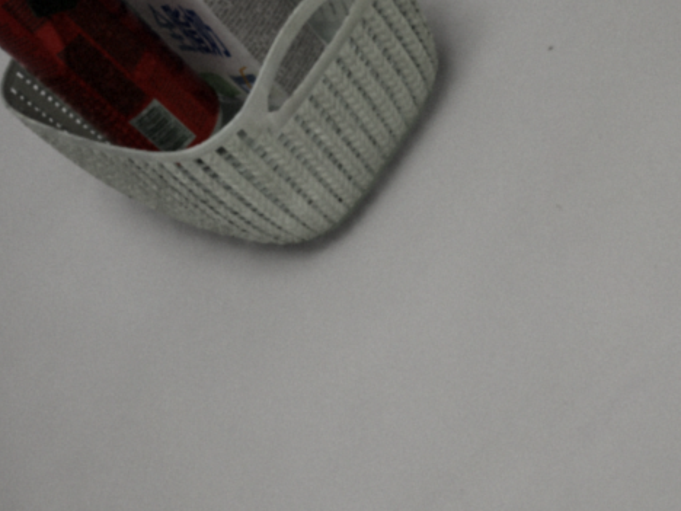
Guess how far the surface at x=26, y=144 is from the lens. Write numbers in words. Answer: Thirty-eight inches
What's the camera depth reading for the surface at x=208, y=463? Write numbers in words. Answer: Twenty-eight inches
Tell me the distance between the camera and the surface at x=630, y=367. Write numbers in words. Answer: Twenty-four inches
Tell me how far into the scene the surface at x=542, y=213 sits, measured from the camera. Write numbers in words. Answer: Twenty-seven inches
